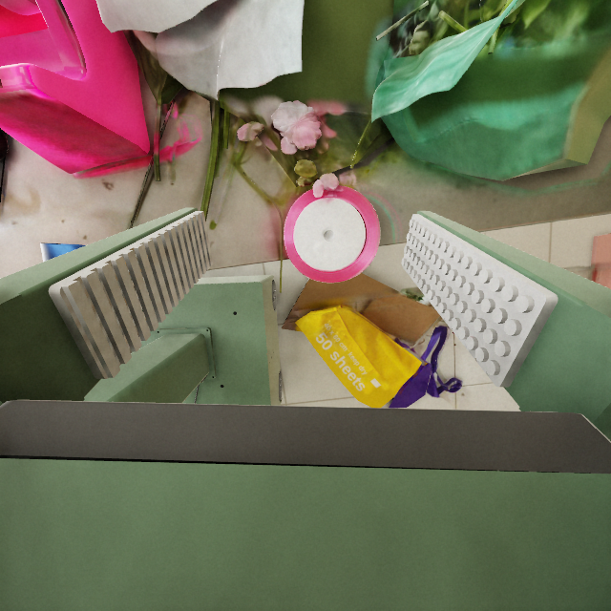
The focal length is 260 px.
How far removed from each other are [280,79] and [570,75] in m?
0.18

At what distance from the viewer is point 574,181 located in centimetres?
22.5

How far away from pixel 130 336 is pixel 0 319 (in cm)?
2.4

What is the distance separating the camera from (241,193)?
0.770 feet

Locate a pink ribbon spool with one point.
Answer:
(346, 239)

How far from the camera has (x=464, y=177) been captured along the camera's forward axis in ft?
0.74

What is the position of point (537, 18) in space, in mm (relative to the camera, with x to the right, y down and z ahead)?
(131, -162, 148)

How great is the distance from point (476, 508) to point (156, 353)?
0.80 m

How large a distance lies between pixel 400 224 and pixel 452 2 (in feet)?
0.44

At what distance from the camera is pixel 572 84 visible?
0.15 metres

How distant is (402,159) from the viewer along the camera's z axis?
226mm

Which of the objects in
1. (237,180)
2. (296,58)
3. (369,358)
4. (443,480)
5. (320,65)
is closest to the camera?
(443,480)

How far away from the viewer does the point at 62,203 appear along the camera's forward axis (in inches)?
9.49

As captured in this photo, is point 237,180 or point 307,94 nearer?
point 307,94

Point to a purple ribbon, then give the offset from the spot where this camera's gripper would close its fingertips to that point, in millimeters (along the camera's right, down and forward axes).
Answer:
[408,394], offset (469, 440, 1088)

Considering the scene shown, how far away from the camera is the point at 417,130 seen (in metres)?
0.19

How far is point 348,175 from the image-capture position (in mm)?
229

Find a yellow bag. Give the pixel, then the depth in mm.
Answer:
[345,347], 1051 mm

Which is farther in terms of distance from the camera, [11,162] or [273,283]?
[273,283]

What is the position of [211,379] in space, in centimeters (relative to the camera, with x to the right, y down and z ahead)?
(-32.3, 25.4, 90.4)
